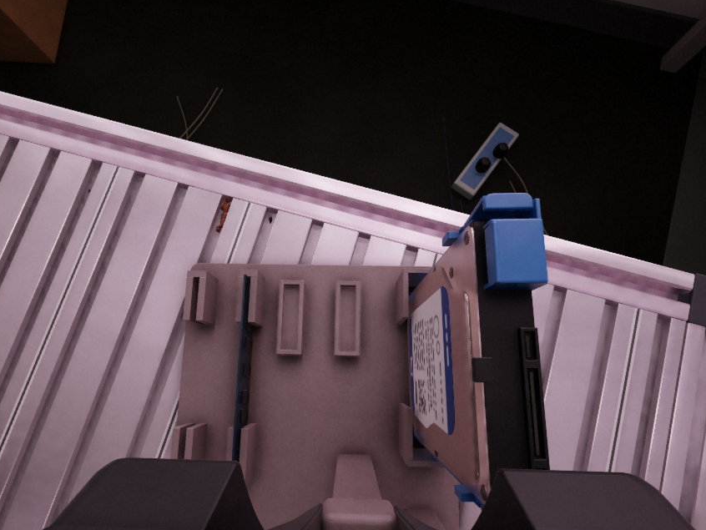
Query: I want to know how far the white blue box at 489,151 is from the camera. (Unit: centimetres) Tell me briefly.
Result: 120.4 centimeters from the camera.
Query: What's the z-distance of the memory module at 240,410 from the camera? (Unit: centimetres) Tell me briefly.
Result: The memory module at 240,410 sits about 23.0 centimeters away.
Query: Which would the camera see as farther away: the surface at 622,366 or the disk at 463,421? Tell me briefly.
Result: Looks like the surface at 622,366.
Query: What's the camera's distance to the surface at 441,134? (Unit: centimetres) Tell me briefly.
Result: About 126.2 centimeters.
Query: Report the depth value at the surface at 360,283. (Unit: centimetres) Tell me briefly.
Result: Close to 28.2 centimeters.
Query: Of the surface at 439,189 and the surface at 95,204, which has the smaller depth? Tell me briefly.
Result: It looks like the surface at 95,204 is nearer.
